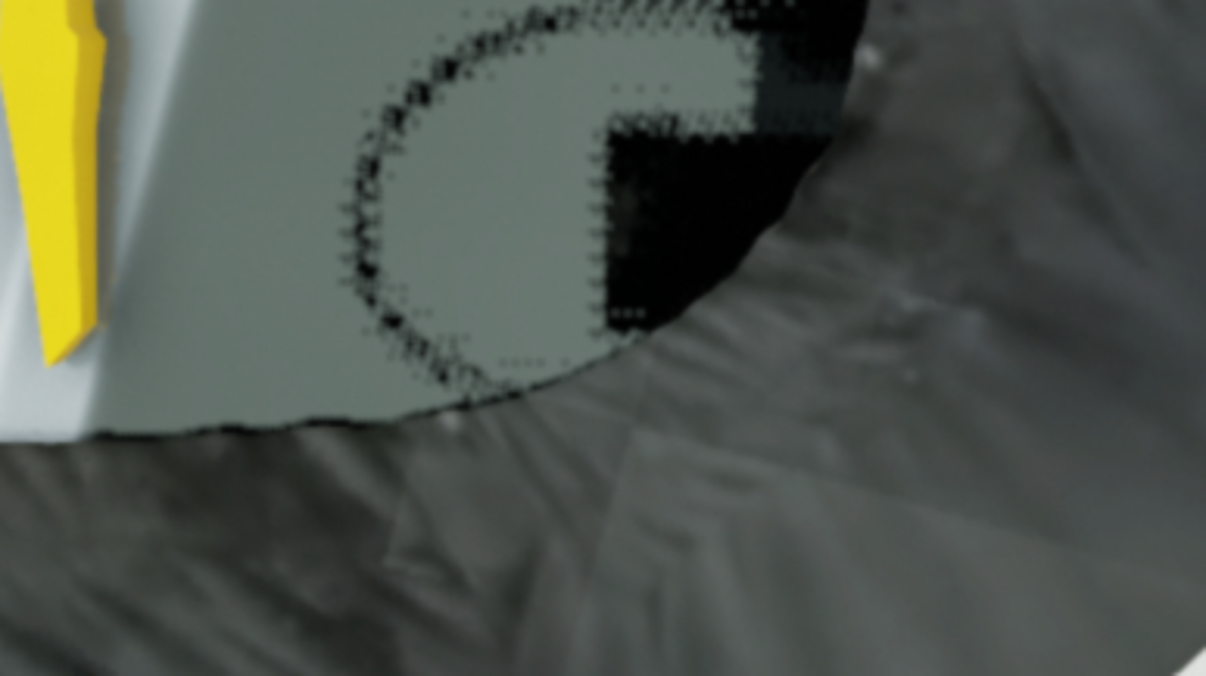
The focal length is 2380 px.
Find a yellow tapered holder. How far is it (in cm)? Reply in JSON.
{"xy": [38, 10], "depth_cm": 35.9}
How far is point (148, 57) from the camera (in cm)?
37.5
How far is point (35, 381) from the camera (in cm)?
38.0
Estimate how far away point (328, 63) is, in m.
0.375
